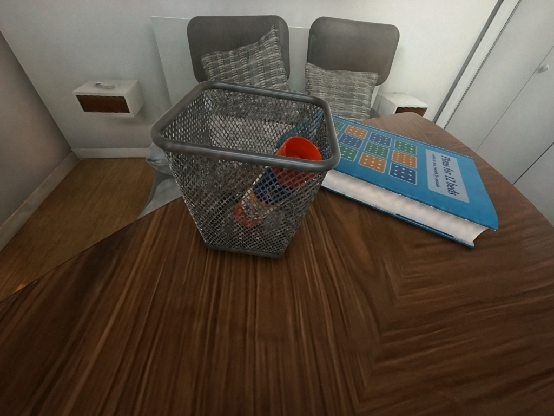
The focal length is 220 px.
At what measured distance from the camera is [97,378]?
125mm

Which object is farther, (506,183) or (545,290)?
(506,183)

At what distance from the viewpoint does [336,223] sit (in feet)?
0.77

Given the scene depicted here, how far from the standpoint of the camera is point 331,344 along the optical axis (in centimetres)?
15.3

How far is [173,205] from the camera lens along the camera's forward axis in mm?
224

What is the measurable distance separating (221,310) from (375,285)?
0.13 m

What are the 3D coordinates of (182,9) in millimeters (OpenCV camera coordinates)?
(-604, -1268, 1438)

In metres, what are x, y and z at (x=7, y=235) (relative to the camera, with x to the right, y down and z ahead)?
(-1.576, 0.163, 1.317)

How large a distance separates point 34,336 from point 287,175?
0.587 feet

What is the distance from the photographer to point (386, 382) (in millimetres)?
142

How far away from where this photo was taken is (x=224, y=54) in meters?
1.30

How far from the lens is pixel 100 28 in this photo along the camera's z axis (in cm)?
143.3

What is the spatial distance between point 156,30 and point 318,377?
1.98m

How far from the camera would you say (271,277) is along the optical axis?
0.599 feet

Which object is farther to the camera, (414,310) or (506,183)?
(506,183)

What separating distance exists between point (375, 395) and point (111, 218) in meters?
1.81

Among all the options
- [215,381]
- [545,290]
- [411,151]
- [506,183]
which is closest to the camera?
[215,381]
